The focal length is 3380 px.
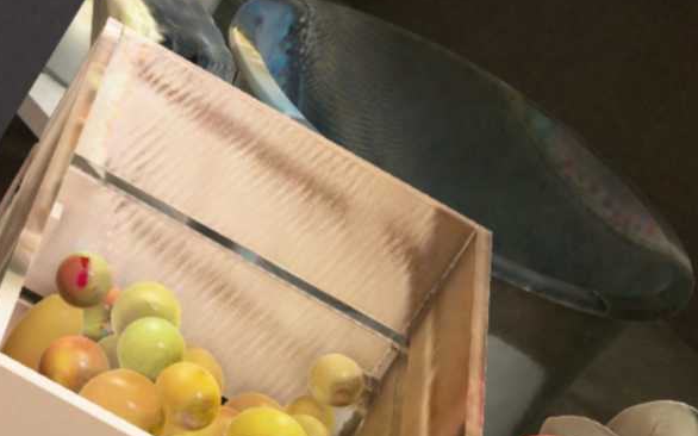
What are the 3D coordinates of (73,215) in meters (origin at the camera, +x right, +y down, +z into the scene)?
(-0.173, -0.002, 2.116)

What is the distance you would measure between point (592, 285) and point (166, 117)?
1.479 ft

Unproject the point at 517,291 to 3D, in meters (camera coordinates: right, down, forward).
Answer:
(0.109, 0.047, 2.186)

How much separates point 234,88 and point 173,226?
3.87 inches

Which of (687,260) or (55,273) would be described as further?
(687,260)

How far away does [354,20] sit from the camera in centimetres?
243.1

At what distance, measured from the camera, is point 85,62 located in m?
2.052

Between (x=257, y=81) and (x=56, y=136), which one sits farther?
(x=257, y=81)

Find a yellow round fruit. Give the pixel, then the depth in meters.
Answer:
[344,384], 2.095 meters

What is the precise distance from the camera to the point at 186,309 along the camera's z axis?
2.134 m

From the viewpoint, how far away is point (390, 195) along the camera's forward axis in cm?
209.9

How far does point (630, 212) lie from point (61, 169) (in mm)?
689

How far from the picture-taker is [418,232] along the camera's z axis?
2.107 meters

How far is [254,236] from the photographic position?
6.935ft

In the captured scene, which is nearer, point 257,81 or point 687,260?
point 257,81

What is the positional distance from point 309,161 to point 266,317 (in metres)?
0.109

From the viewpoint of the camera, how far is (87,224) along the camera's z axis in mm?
2117

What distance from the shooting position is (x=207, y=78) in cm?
207.9
